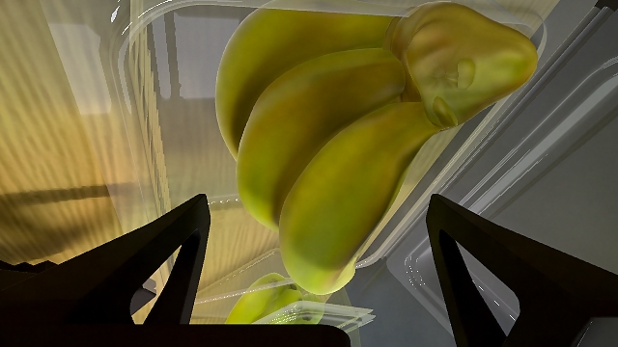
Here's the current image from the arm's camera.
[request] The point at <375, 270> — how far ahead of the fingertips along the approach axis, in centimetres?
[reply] 18.7 cm
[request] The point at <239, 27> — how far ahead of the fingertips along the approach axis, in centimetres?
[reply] 1.5 cm
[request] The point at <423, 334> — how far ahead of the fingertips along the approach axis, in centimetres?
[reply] 11.4 cm
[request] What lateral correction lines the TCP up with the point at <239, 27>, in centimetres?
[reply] left: 2.7 cm
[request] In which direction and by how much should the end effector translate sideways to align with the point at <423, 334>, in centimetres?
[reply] right: 12.3 cm
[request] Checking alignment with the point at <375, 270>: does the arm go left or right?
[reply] right
